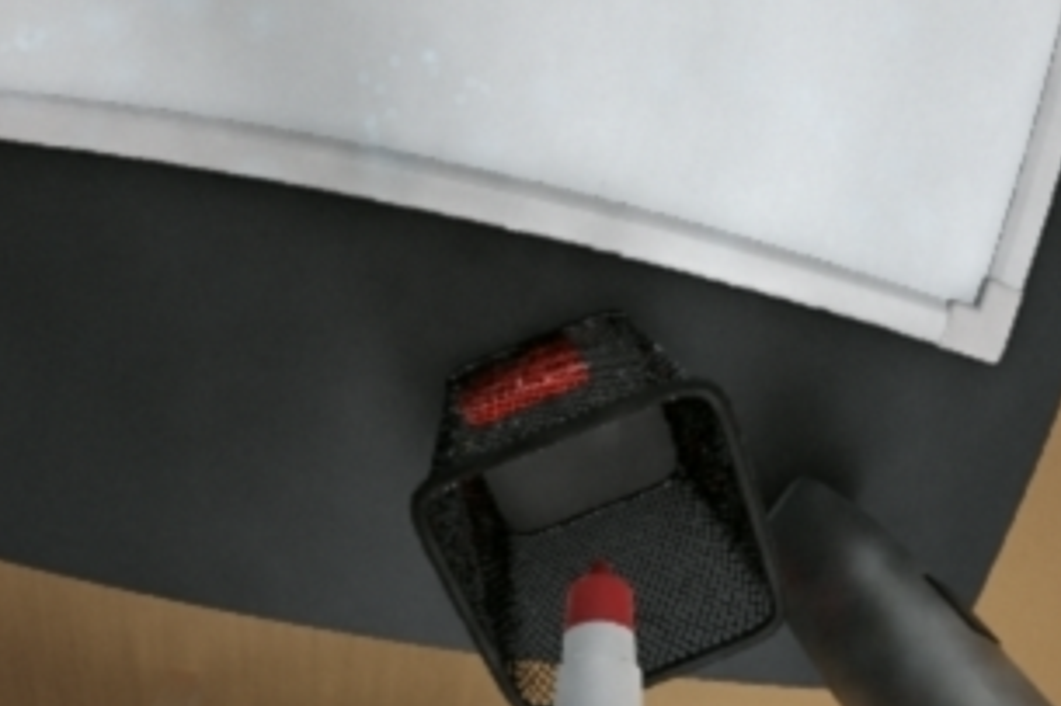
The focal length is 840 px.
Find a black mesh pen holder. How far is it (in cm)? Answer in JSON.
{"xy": [579, 471], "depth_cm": 31.2}
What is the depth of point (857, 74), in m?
0.27
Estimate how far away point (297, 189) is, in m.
0.26
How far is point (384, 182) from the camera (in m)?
0.25
